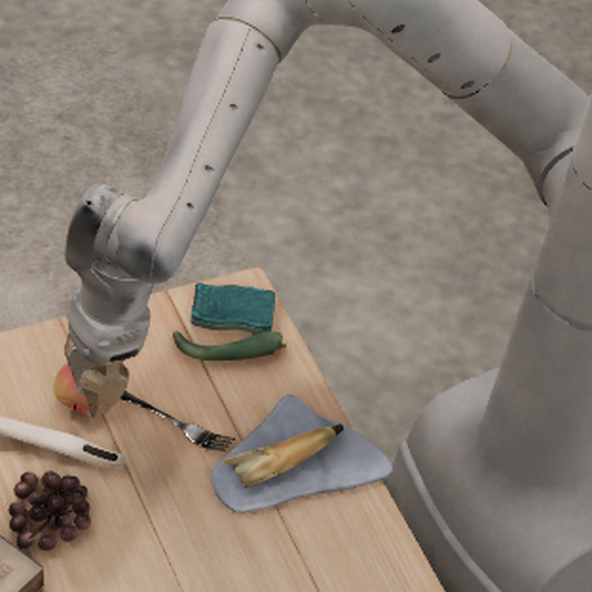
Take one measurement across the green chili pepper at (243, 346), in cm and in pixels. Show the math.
Physical size ≈ 15.2 cm
Endpoints: (174, 345), (286, 347)
Size in pixels = √((286 − 174)² + (347 − 345)²) = 112 px
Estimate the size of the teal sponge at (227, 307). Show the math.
Physical size ≈ 11.0 cm
Endpoints: (193, 304), (272, 311)
Size in pixels = √((272 − 193)² + (311 − 304)²) = 79 px
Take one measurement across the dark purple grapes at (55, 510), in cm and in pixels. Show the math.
Physical size ≈ 9.5 cm
Endpoints: (9, 514), (91, 508)
Size in pixels = √((91 − 9)² + (514 − 508)²) = 82 px
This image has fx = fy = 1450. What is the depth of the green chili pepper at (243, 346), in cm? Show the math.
Depth = focal length × physical size / size in pixels = 1450 × 15.2 / 112 = 196.8 cm
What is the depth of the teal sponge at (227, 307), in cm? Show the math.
Depth = focal length × physical size / size in pixels = 1450 × 11.0 / 79 = 201.9 cm
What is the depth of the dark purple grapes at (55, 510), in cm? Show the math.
Depth = focal length × physical size / size in pixels = 1450 × 9.5 / 82 = 168.0 cm
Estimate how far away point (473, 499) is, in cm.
214.7
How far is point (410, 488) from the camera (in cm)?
228.3
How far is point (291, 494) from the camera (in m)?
1.863
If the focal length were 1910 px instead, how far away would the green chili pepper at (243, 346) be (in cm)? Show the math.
Depth = focal length × physical size / size in pixels = 1910 × 15.2 / 112 = 259.2 cm
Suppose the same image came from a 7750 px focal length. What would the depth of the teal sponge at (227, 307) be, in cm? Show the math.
Depth = focal length × physical size / size in pixels = 7750 × 11.0 / 79 = 1079.1 cm
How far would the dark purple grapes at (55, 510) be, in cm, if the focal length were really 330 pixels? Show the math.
Depth = focal length × physical size / size in pixels = 330 × 9.5 / 82 = 38.2 cm
